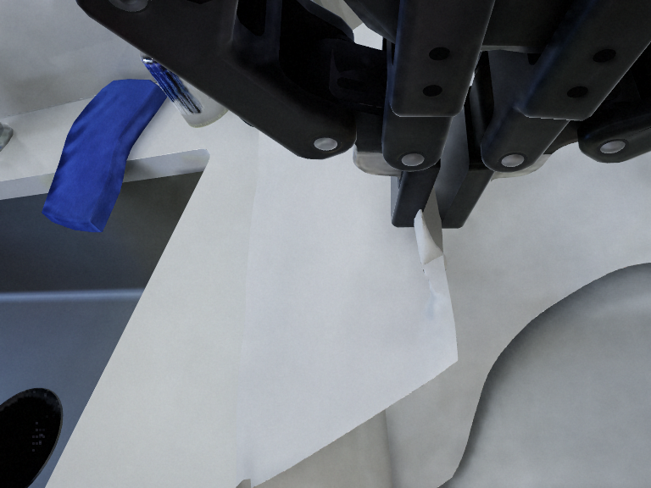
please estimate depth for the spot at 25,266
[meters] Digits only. 0.634
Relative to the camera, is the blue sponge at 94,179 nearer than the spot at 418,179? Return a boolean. False
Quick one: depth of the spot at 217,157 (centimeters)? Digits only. 39.1
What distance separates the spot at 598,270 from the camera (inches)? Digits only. 8.4
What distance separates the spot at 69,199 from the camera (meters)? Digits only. 0.414
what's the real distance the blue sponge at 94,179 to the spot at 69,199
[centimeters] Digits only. 2.1
